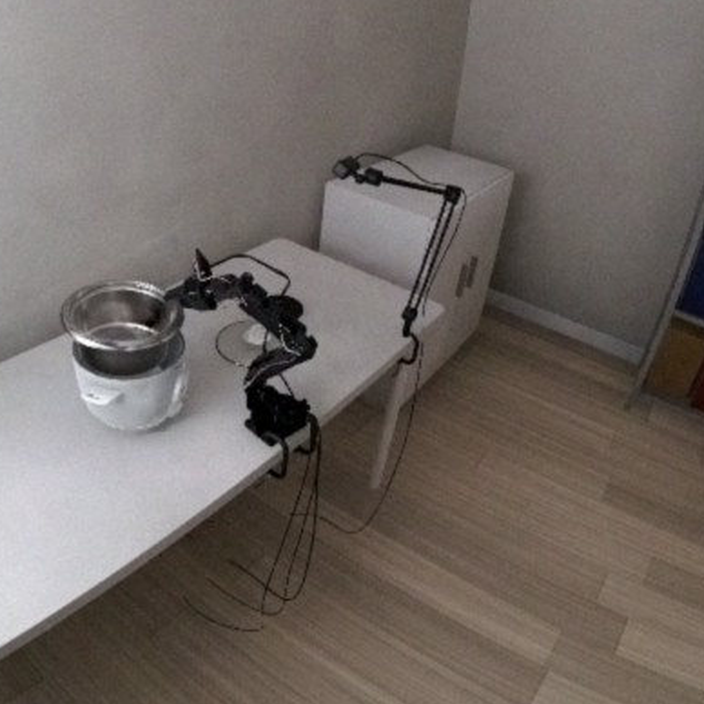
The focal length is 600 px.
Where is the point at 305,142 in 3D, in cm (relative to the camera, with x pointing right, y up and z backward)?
(-14.7, 68.4, -187.8)

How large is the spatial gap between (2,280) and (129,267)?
14.78 inches

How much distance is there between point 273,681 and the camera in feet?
4.74

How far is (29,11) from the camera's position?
910 mm

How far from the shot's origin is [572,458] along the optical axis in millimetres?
2287

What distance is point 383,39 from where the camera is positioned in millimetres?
1999

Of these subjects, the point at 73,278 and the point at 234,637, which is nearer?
the point at 73,278

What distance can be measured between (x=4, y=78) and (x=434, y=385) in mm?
2048

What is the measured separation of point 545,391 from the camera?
2.63 m

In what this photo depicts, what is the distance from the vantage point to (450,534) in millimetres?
1938

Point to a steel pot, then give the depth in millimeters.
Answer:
[129,322], 1143 millimeters

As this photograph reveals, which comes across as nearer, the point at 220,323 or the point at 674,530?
the point at 220,323

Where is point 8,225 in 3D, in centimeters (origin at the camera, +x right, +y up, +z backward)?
(-73.1, 24.6, -111.1)

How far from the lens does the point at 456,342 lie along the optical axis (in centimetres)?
267.4

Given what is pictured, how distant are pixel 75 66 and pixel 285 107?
772 millimetres

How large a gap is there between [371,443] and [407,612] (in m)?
0.72

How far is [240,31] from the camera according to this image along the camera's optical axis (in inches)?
55.56

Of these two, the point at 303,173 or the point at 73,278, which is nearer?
the point at 73,278
